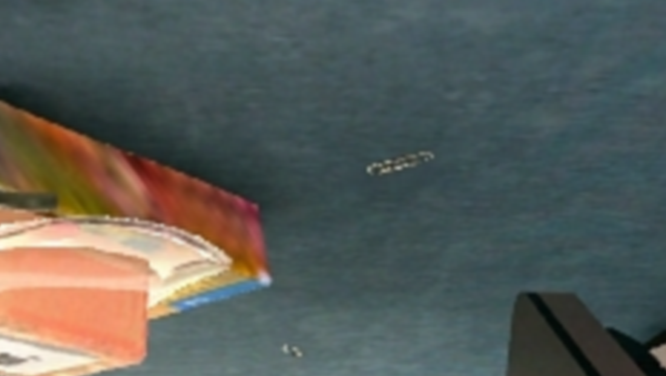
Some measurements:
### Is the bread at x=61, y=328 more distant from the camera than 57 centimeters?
Nope.

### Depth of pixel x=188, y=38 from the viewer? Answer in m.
About 0.337 meters.

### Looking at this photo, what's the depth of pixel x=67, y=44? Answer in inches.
Depth: 13.3 inches.

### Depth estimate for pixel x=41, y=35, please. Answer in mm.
It's about 332 millimeters away.

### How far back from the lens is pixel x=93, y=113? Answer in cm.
It's 38.2 centimeters away.

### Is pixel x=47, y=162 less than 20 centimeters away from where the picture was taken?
Nope.

